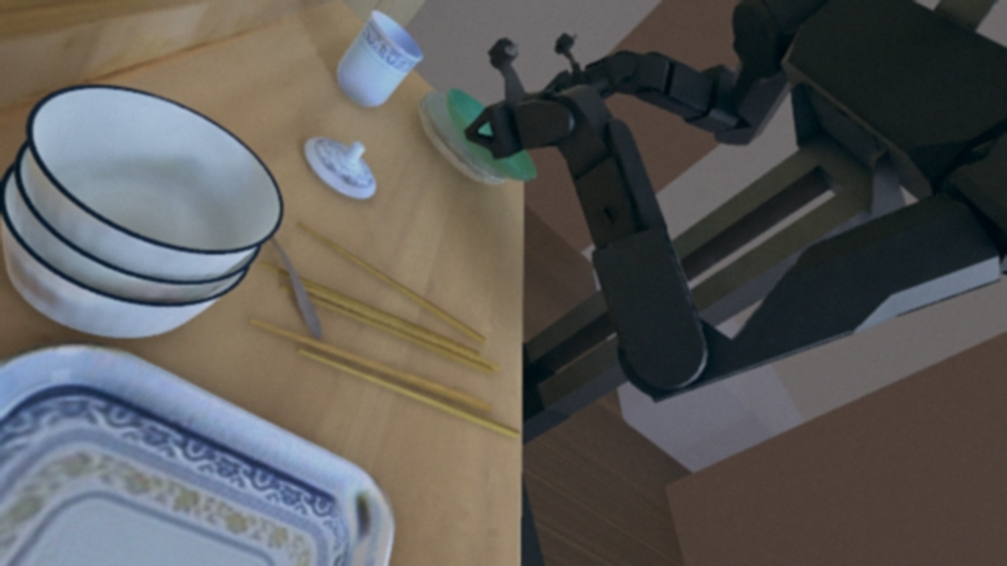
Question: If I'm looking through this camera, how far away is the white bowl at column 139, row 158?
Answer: The white bowl at column 139, row 158 is at a depth of 287 millimetres.

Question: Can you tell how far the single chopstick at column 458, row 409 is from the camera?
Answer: The image puts the single chopstick at column 458, row 409 at a depth of 445 millimetres.

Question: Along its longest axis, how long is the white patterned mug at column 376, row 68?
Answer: The actual length of the white patterned mug at column 376, row 68 is close to 126 millimetres.

